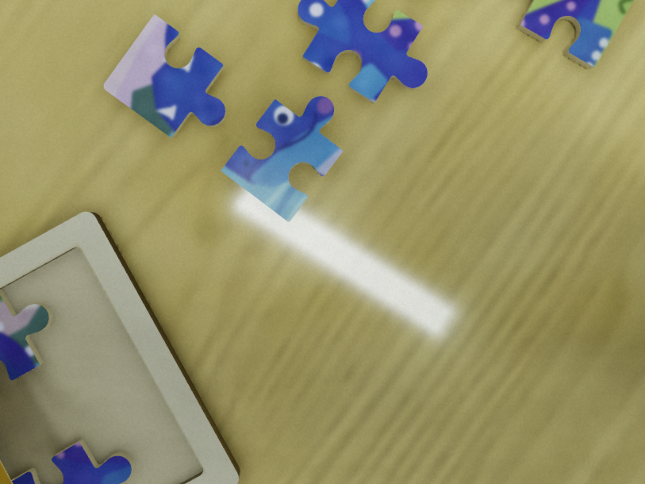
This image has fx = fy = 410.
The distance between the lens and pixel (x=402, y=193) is 138mm.
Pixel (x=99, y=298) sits 130mm from the camera.
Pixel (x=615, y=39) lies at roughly 141mm from the camera.
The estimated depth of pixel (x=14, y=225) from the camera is 130mm.
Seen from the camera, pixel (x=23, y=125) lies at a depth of 129mm.
